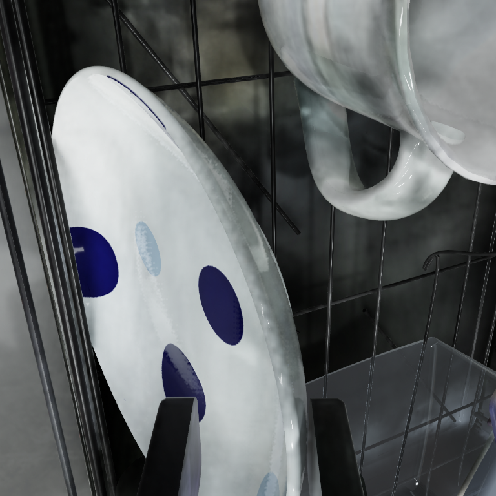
Q: Sighting down the gripper, is the surface at (x=130, y=369) within 40 millimetres of that line?
A: No.
Q: Does the black dish rack near (x=27, y=65) lie left or right of the jaws?
A: From the hand's current position, the black dish rack near (x=27, y=65) is to the left.
Q: Would a 50 millimetres advance of the TCP along its approach vector fall short of the surface at (x=312, y=79)?
A: Yes.
Q: Compute the lateral displacement of the surface at (x=312, y=79) from the center of the fingertips.
A: Laterally, the surface at (x=312, y=79) lies away from the gripper tips by 17 millimetres to the right.
Q: Give the lateral move that would center the gripper on the surface at (x=489, y=304).
A: The side offset from the fingertips to the surface at (x=489, y=304) works out to 152 millimetres to the right.
Q: Quick check: fingertips to the black dish rack near (x=27, y=65), along the approach axis, how far?
A: The along-axis distance from the fingertips to the black dish rack near (x=27, y=65) works out to 86 millimetres.
